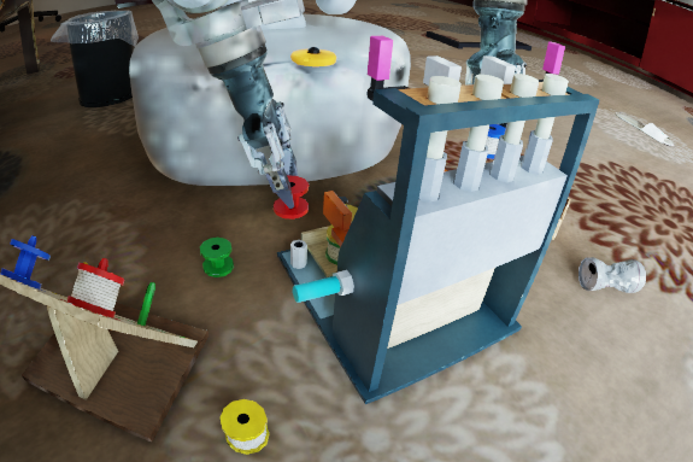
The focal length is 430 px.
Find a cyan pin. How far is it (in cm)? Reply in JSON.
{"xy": [332, 286], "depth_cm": 42.6}
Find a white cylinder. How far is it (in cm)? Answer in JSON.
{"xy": [440, 94], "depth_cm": 30.4}
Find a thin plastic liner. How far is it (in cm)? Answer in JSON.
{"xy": [71, 34], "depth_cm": 100.7}
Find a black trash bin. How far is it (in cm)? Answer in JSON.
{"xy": [95, 71], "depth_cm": 108.5}
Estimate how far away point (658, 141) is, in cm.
125.5
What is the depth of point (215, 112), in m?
0.63
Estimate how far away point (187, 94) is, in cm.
61.0
